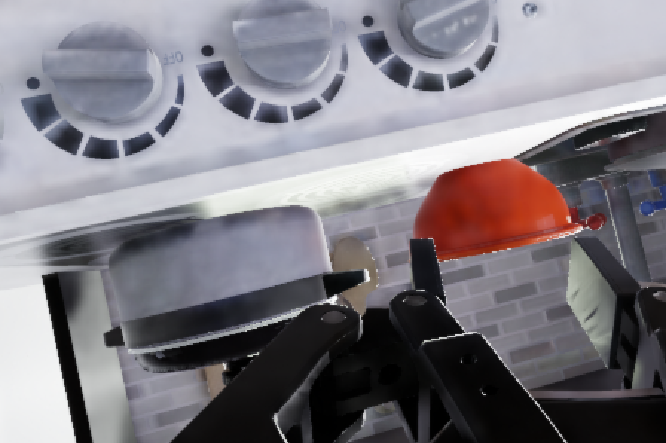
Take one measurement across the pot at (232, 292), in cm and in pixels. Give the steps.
Physical size ≈ 5.6 cm
Edge pixels: (213, 217), (240, 326)
Size in the image = √((240 - 213)² + (326 - 217)²) = 112 px
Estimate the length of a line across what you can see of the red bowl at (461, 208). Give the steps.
Physical size ≈ 8.9 cm
Edge pixels: (413, 223), (560, 191)
Size in the image = √((560 - 413)² + (223 - 191)²) = 150 px
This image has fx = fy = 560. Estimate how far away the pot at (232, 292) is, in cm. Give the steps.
Depth = focal length · physical size / size in the image = 560 · 5.6 / 112 = 28.0 cm
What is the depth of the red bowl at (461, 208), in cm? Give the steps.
Depth = focal length · physical size / size in the image = 560 · 8.9 / 150 = 33.2 cm
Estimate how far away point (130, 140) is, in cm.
23.1
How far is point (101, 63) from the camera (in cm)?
21.0
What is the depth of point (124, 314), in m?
0.292
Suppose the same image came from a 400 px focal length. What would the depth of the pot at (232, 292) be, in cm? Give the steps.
Depth = focal length · physical size / size in the image = 400 · 5.6 / 112 = 20.0 cm
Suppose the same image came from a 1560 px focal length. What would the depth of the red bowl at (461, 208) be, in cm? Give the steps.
Depth = focal length · physical size / size in the image = 1560 · 8.9 / 150 = 92.6 cm
